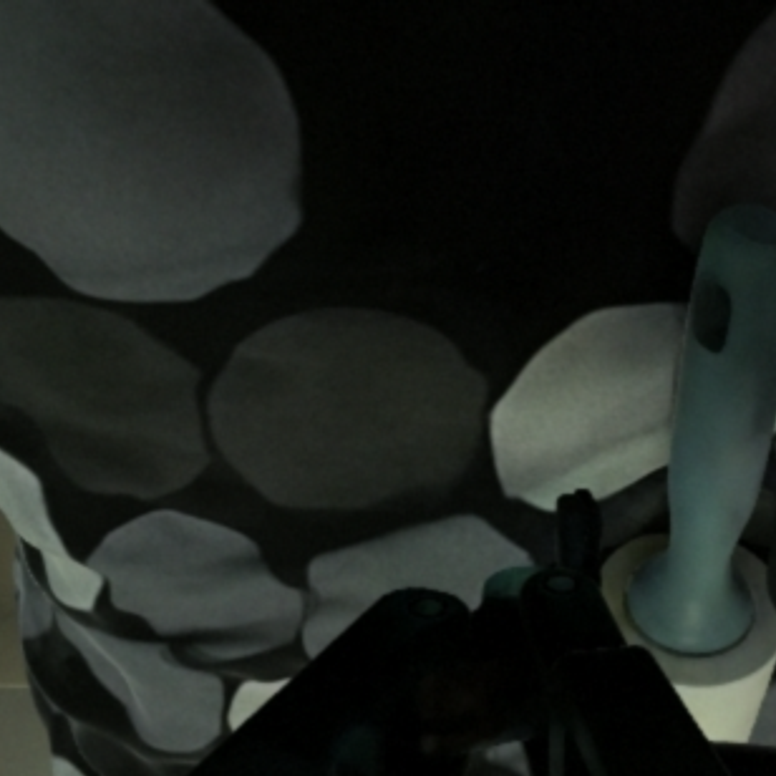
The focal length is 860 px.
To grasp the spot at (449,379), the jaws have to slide left.
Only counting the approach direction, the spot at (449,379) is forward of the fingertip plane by 8.1 cm.
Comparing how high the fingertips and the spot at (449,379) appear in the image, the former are lower.
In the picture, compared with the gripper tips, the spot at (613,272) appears higher.
